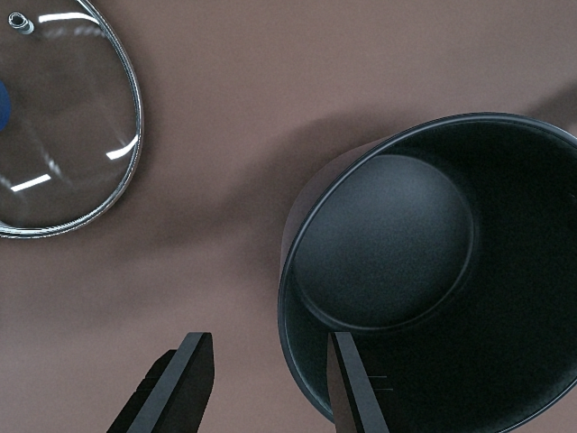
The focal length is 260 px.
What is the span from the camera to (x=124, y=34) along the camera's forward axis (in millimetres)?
164

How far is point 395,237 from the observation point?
201 mm

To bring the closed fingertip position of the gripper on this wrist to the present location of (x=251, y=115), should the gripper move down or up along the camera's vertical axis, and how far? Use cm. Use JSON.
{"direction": "up", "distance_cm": 11.9}

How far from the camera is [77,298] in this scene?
200mm

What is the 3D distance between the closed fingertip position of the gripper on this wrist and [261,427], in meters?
0.212

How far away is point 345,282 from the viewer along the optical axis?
20.6 cm

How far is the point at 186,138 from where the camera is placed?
0.180m

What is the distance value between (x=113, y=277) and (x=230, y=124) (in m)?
0.147

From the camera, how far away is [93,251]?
193mm

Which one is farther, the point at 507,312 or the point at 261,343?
the point at 261,343

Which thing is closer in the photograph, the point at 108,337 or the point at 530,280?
the point at 530,280

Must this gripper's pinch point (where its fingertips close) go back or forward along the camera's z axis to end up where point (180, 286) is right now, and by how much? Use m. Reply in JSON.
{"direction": "forward", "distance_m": 0.119}

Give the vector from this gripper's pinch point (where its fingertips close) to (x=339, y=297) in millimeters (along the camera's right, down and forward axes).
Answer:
(48, 17, 125)

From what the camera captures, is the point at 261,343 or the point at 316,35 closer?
the point at 316,35

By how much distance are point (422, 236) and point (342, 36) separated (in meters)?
0.156

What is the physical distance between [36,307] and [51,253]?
0.158 feet

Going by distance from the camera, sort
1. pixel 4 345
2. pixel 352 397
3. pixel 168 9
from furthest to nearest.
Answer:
pixel 4 345
pixel 168 9
pixel 352 397

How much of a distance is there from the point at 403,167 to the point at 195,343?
176 mm

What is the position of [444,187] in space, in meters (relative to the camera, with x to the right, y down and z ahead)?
(0.119, -0.022, 0.195)

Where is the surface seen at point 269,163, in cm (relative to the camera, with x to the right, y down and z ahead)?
(-1.4, -3.8, 18.7)

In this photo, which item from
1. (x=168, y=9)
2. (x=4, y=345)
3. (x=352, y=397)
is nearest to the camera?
(x=352, y=397)

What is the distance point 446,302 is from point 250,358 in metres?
0.172

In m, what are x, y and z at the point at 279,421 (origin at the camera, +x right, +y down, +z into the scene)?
(-0.008, 0.189, 0.236)

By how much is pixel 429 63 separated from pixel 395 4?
0.147 ft

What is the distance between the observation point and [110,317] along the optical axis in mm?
205

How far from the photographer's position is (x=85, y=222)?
17.7 centimetres

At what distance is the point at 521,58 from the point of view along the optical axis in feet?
0.595
